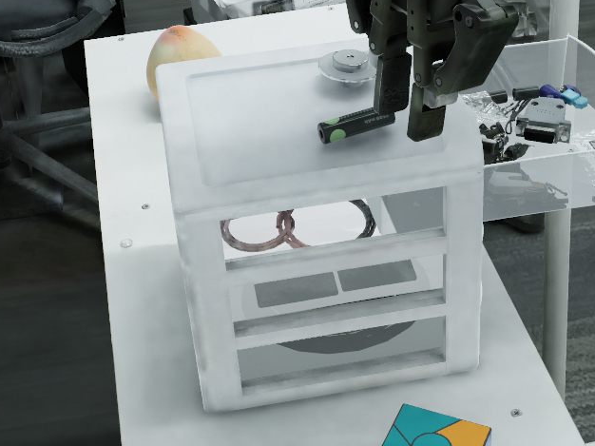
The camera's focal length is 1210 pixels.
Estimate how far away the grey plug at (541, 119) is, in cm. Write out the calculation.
Actual size ~ 3.9 cm
Edges: (517, 116), (571, 123)
Size in the image = sqrt((571 - 517)**2 + (123 - 116)**2) = 54 px
Distance = focal length * actual size / size in the image = 1210 * 3.9 / 54 = 87.4 cm
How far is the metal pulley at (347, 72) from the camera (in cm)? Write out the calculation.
Actual size ~ 2.7 cm
Edges: (347, 49), (347, 87)
Size in the image = 87 - 49 = 38 px
Distance = focal length * actual size / size in the image = 1210 * 2.7 / 38 = 86.0 cm
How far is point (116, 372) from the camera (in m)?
0.859
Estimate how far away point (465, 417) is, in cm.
80.9
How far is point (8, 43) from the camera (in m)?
1.898
